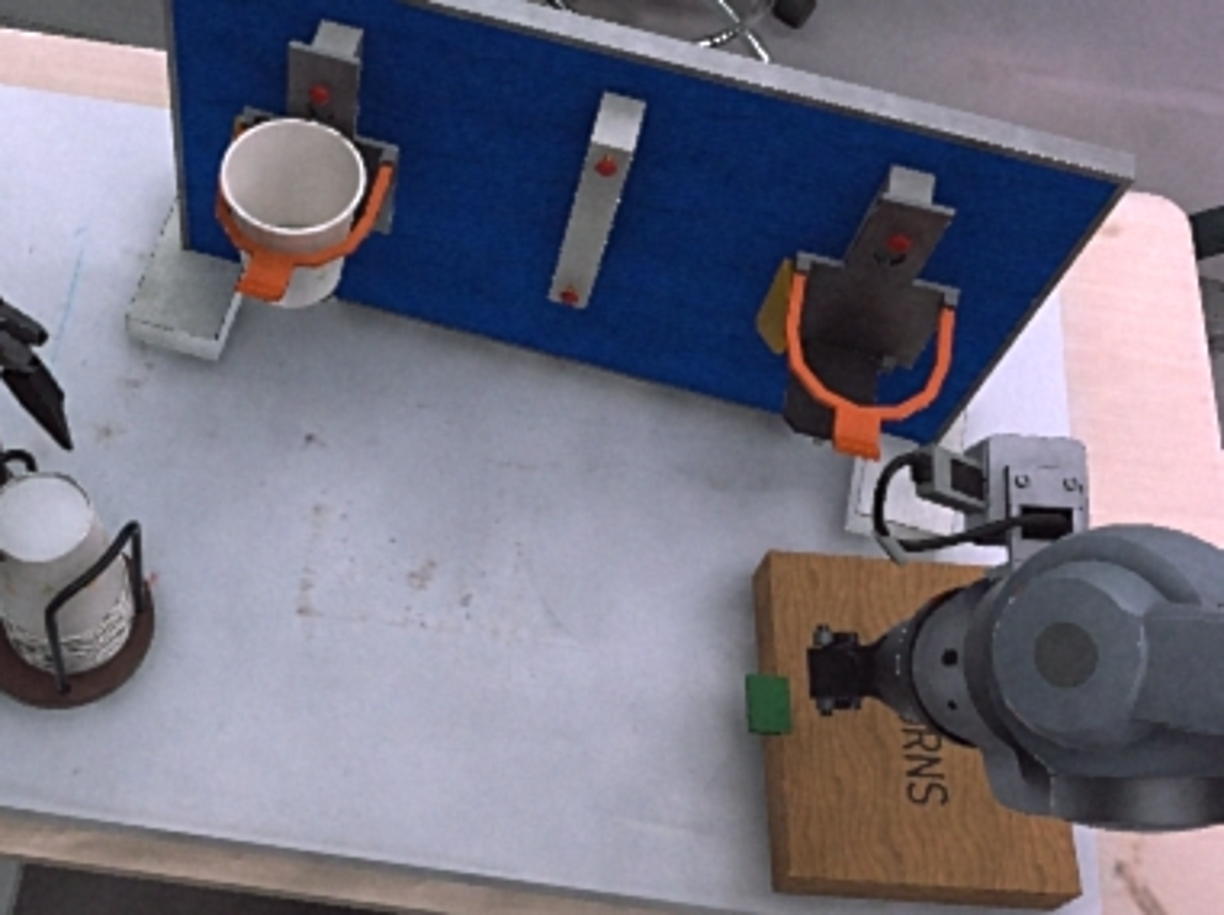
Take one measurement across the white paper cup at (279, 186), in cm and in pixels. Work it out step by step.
Actual size ≈ 7.2 cm
Opposite edges: (221, 186), (362, 186)
Size in pixels = 362 - 221 = 141 px
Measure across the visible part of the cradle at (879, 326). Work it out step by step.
Actual size ≈ 9.5 cm
Opposite edges: (768, 298), (950, 344)
Size in pixels = √((950 - 768)² + (344 - 298)²) = 188 px
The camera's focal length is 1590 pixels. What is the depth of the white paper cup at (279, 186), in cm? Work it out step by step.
Depth = focal length · actual size / size in pixels = 1590 · 7.2 / 141 = 81.2 cm
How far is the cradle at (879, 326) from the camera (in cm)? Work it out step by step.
Depth = focal length · actual size / size in pixels = 1590 · 9.5 / 188 = 80.3 cm
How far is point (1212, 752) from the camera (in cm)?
52.6
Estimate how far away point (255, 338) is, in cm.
103.3
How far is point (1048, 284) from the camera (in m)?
0.849
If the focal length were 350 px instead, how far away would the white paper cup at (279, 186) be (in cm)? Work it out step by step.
Depth = focal length · actual size / size in pixels = 350 · 7.2 / 141 = 17.9 cm
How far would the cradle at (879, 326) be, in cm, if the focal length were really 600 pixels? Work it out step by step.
Depth = focal length · actual size / size in pixels = 600 · 9.5 / 188 = 30.3 cm
